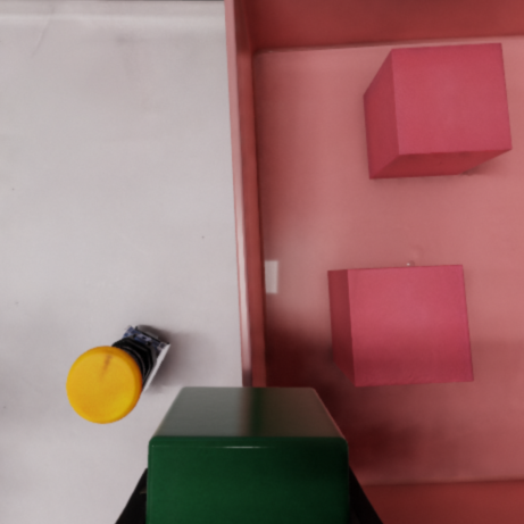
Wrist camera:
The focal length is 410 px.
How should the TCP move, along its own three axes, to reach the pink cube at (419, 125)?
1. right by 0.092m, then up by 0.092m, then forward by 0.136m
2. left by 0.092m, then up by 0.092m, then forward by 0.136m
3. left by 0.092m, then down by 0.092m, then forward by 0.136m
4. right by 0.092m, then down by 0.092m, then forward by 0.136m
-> 1. right by 0.092m, then up by 0.092m, then forward by 0.136m
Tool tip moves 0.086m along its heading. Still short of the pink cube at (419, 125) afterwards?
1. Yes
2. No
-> 1. Yes
